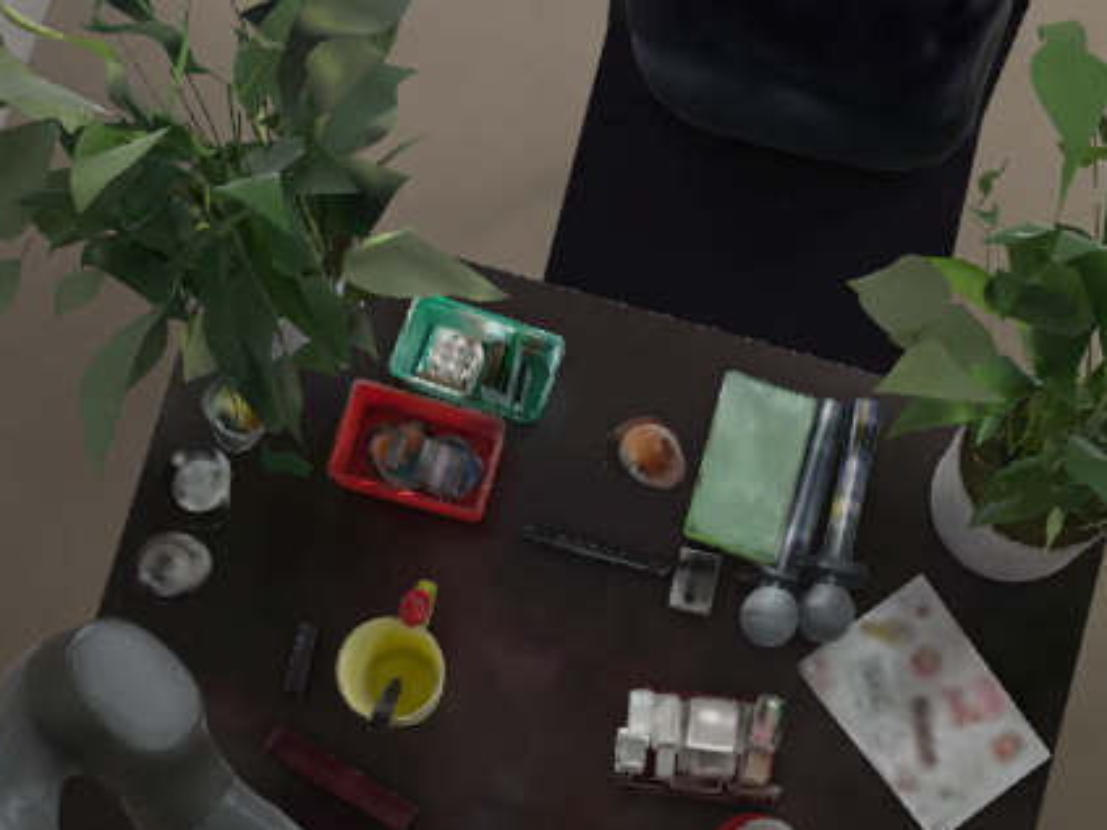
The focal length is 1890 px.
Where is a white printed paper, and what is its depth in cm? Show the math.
Position in the image: (906, 716)
Edges: (858, 620), (991, 798)
Apparent size = √((991 - 858)² + (798 - 620)²) = 222 px
Real size ≈ 20.5 cm
Distance from the camera = focal length × real size / apparent size = 1890 × 20.5 / 222 = 174.5 cm
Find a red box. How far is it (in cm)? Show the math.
Position in the image: (469, 422)
Edges: (338, 428), (494, 471)
Apparent size = √((494 - 338)² + (471 - 428)²) = 162 px
Real size ≈ 15.1 cm
Distance from the camera = focal length × real size / apparent size = 1890 × 15.1 / 162 = 176.2 cm
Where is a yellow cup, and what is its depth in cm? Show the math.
Position in the image: (362, 676)
Edges: (337, 661), (439, 650)
Apparent size = √((439 - 337)² + (661 - 650)²) = 103 px
Real size ≈ 9.1 cm
Distance from the camera = focal length × real size / apparent size = 1890 × 9.1 / 103 = 167.0 cm
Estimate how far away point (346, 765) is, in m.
1.716
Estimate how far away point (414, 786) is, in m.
1.743
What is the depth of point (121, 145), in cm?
140.9
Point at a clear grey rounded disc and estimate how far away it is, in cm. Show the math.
Position in the image: (181, 472)
Edges: (194, 445), (194, 528)
Apparent size = 528 - 445 = 83 px
Real size ≈ 8.0 cm
Distance from the camera = focal length × real size / apparent size = 1890 × 8.0 / 83 = 182.2 cm
